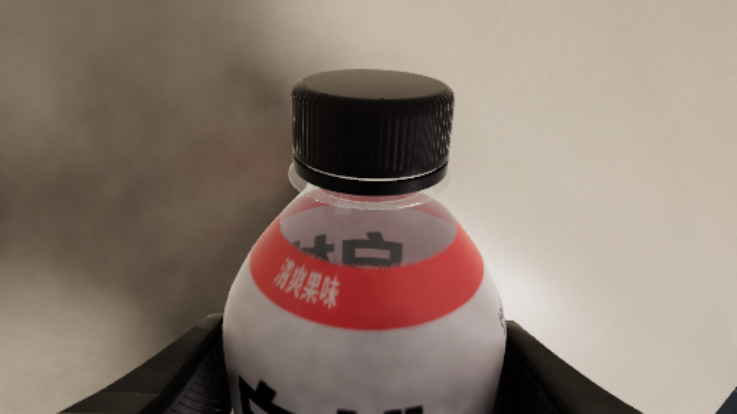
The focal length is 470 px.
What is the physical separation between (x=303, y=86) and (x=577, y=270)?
20.0 centimetres

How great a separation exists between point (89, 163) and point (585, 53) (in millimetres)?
167

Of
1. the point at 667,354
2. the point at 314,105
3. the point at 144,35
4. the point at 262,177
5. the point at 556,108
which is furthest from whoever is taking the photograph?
the point at 667,354

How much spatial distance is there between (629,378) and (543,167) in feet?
0.76

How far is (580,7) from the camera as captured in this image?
6.50 inches

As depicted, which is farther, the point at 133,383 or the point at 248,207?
the point at 248,207

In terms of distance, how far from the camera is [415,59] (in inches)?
5.47

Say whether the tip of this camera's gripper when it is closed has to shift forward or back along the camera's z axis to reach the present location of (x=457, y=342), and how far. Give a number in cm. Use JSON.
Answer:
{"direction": "back", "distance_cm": 3.8}

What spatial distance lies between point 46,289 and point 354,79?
0.09m

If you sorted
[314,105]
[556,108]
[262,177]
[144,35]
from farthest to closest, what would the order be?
[556,108] → [262,177] → [144,35] → [314,105]

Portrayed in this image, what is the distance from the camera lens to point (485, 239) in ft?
0.62

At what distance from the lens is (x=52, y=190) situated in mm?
104

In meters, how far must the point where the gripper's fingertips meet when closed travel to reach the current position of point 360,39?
0.08

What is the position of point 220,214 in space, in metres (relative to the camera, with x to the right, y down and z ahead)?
(-0.040, 0.002, 0.127)

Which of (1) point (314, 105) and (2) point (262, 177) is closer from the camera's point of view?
(1) point (314, 105)

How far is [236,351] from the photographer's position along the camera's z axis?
0.10m

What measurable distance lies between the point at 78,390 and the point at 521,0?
0.17 m

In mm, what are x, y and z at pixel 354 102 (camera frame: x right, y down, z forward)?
(-2, -17, 77)

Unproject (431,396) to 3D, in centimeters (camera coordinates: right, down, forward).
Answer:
(1.1, 3.5, 8.6)

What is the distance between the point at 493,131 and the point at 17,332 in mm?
151

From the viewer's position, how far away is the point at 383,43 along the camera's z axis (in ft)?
0.43

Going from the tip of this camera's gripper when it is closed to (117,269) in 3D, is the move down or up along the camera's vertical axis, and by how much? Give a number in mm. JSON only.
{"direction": "up", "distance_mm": 21}

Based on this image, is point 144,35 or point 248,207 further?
point 248,207

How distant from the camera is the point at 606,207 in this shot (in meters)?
0.23

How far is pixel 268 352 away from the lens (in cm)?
8.8

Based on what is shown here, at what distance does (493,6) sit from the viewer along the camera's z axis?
0.15 meters

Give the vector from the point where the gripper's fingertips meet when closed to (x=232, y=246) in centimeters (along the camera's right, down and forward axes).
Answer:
(-3.7, -2.6, 0.6)
